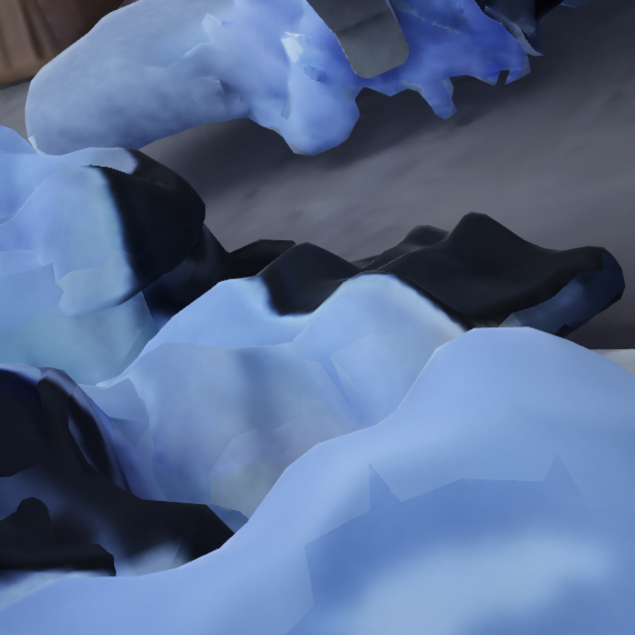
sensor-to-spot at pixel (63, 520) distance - 18.1 inches
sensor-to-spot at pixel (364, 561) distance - 12.0 inches
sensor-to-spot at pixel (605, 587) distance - 11.6 inches
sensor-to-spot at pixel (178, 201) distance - 26.1 inches
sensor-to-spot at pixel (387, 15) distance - 29.7 inches
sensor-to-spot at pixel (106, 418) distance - 20.1 inches
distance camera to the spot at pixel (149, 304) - 25.3 inches
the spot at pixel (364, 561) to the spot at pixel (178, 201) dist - 14.4 inches
